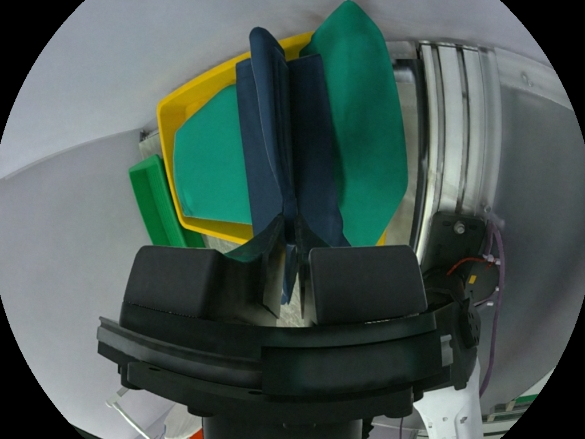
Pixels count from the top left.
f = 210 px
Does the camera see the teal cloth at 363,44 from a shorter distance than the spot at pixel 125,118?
yes
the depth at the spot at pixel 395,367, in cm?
2.3 centimetres
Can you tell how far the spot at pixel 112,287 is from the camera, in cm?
47.7 centimetres
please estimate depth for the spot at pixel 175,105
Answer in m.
0.300 metres
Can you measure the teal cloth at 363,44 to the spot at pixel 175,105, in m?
0.341 metres
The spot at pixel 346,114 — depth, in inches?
5.8 inches
